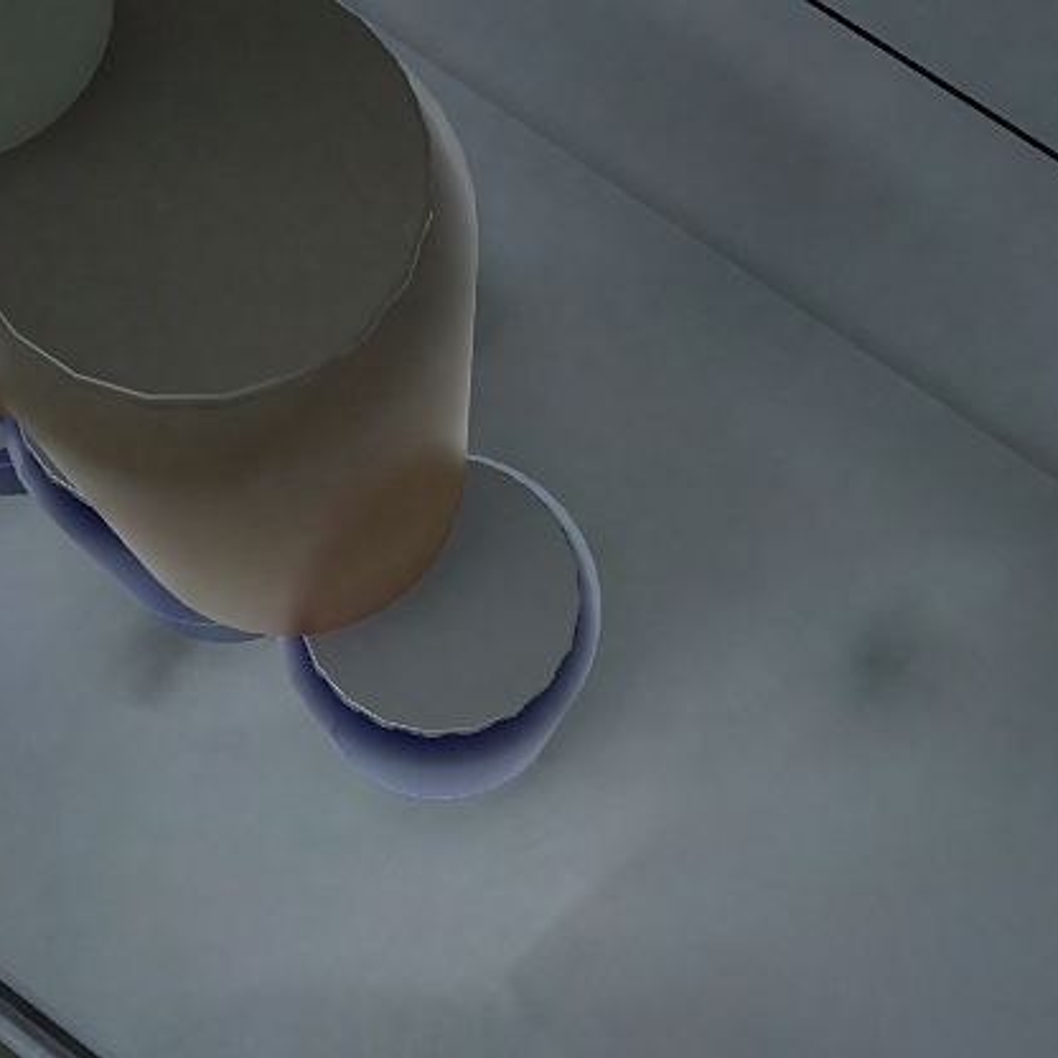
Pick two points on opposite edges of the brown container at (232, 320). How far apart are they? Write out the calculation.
True size ≈ 6.2 cm
Opposite edges: (61, 472), (452, 127)
Size in pixels = √((452 − 61)² + (472 − 127)²) = 521 px
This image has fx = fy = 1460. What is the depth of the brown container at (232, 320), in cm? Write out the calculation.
Distance from the camera = focal length × true size ÷ size in pixels = 1460 × 6.2 ÷ 521 = 17.4 cm
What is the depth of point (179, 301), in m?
0.159
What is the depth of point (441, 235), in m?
0.168
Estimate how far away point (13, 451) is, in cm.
29.0
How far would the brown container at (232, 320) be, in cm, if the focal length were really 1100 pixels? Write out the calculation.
Distance from the camera = focal length × true size ÷ size in pixels = 1100 × 6.2 ÷ 521 = 13.1 cm
